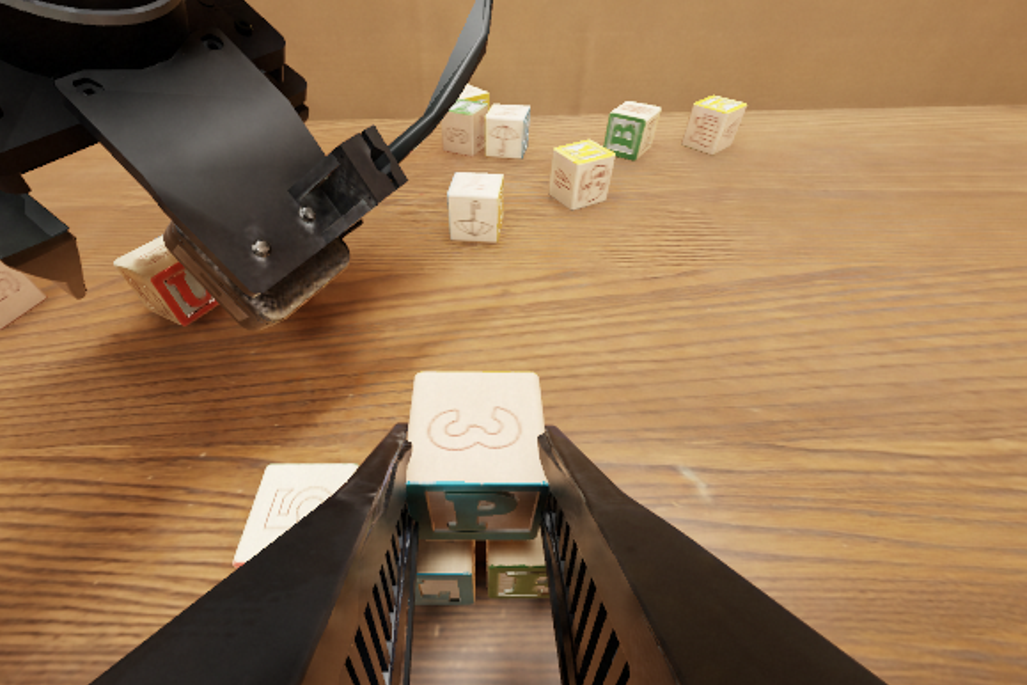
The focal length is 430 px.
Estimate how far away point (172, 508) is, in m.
0.159
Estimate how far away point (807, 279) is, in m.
0.240
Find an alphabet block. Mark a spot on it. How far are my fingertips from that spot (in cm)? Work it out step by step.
Where the fingertips would meet: at (476, 446), depth ~ 10.4 cm
Alphabet block: at (479, 421), depth ~ 9.2 cm
Forward = object depth - fingertip depth = 9.2 - 10.4 = -1.2 cm
Right of the fingertips ~ 0.1 cm
Down from the fingertips ~ -0.7 cm
Straight-line distance = sqrt(forward**2 + right**2 + down**2) = sqrt((-1.2)**2 + 0.1**2 + (-0.7)**2) = 1.4 cm
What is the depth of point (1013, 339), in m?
0.206
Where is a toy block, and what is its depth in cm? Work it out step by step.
Pixel: (483, 213)
Opposite edges: (475, 174), (475, 241)
Size in pixels = 241 - 174 = 67 px
True size ~ 3.8 cm
Depth = focal length * true size / size in pixels = 430 * 3.8 / 67 = 24.4 cm
